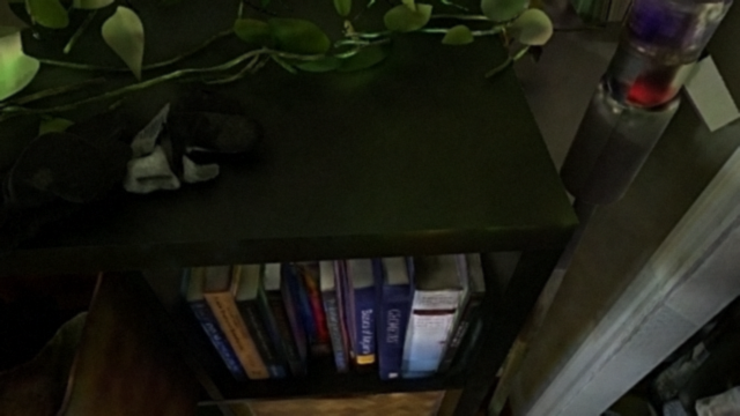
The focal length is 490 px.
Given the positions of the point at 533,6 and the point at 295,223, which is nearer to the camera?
the point at 295,223

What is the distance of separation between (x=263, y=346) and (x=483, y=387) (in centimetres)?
32.1

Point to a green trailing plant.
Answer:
(128, 30)

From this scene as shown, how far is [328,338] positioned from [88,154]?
0.455 m

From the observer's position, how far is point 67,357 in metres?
0.522

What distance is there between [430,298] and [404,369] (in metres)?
0.213

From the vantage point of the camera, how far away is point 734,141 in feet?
2.249

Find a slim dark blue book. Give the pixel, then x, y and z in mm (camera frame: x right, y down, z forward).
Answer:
(198,301), at (-181, 98, 517)

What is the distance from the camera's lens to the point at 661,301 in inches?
33.74

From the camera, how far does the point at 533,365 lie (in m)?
1.497

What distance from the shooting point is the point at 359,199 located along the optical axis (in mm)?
420

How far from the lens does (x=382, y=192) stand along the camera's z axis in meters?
0.426

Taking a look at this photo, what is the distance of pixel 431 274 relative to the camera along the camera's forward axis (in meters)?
0.535

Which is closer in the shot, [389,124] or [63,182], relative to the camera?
[63,182]

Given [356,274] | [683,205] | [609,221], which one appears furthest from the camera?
[609,221]

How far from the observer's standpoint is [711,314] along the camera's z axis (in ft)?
2.962

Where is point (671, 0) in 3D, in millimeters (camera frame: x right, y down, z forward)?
(288, -198, 470)

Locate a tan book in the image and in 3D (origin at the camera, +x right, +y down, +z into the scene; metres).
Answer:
(220, 277), at (-0.159, 0.074, 0.523)

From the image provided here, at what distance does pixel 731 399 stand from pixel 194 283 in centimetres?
83.9

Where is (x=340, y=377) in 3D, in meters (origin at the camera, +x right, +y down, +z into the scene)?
(-0.042, 0.241, 0.699)
